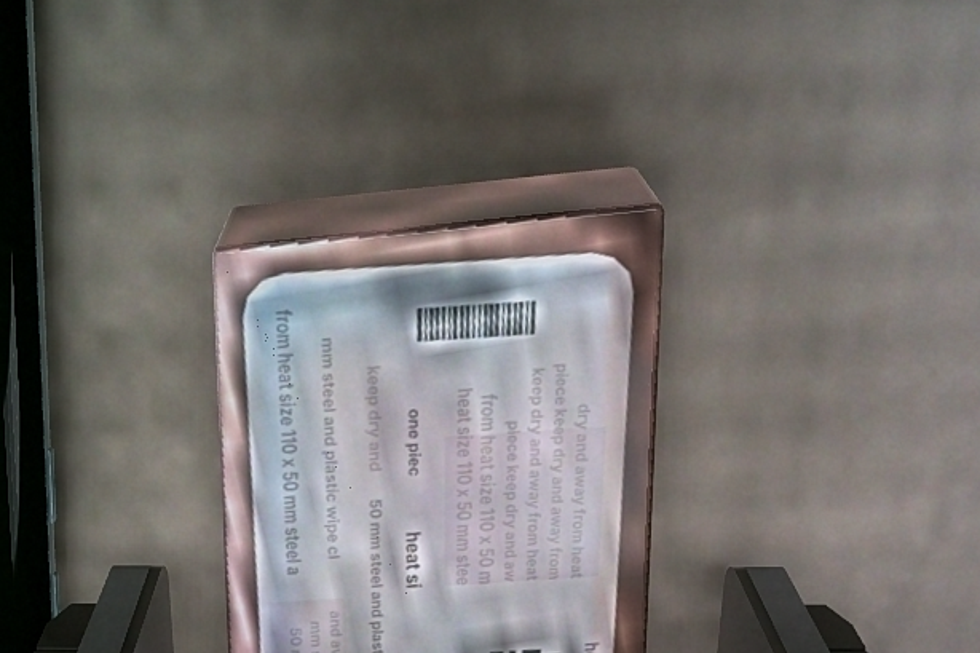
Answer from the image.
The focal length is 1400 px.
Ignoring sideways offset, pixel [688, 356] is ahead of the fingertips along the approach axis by 0.012 m.
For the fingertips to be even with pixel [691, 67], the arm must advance 0.011 m.
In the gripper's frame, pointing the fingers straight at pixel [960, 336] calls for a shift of 0.069 m right and 0.037 m up.
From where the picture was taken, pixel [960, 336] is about 0.188 m away.
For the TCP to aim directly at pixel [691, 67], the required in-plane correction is 0.030 m right and 0.072 m up.
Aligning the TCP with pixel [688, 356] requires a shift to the right.
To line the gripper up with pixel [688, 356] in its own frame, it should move 0.033 m right and 0.034 m up.
